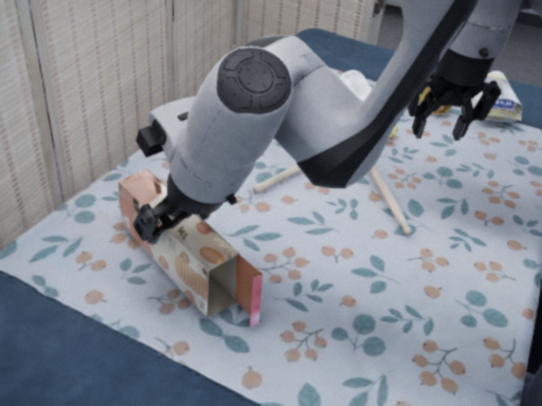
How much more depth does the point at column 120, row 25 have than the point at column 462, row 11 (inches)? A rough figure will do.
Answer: 27
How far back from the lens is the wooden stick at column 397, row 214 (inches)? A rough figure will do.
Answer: 38
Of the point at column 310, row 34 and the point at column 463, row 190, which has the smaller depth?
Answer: point at column 463, row 190
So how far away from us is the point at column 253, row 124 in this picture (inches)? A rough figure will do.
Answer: 20
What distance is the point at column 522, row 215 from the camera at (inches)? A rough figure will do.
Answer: 39
